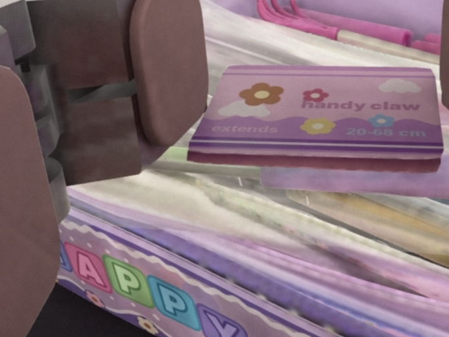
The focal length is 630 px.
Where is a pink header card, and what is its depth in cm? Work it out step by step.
Position in the image: (335, 120)
Edge pixels: (207, 108), (439, 113)
Span in pixels = √((439 − 207)² + (113 − 108)²) = 232 px
Actual span ≈ 5.4 cm
Distance = focal length × actual span ÷ span in pixels = 630 × 5.4 ÷ 232 = 14.7 cm
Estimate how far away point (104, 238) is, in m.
0.208
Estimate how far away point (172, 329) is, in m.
0.212
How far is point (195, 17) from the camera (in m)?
0.133
